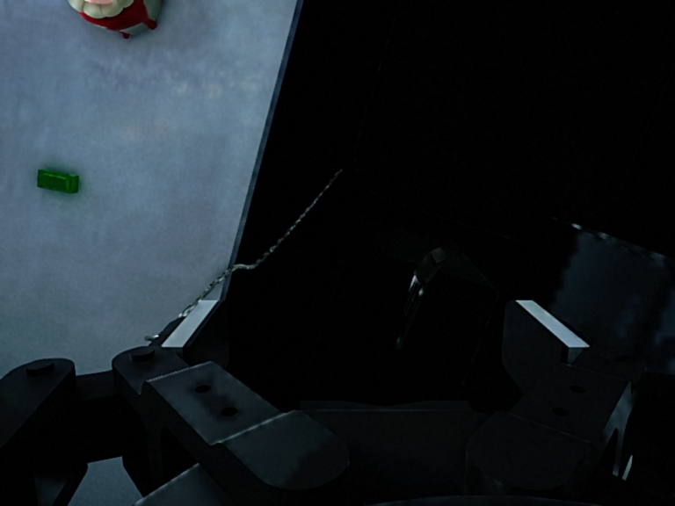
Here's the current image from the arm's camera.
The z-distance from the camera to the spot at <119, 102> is 16 inches.
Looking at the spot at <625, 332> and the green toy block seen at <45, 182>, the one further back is the spot at <625, 332>.
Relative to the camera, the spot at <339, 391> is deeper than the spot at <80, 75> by 12 inches.
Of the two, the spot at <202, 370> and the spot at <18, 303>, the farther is the spot at <18, 303>.
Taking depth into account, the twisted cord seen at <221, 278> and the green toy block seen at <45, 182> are 7 inches apart.
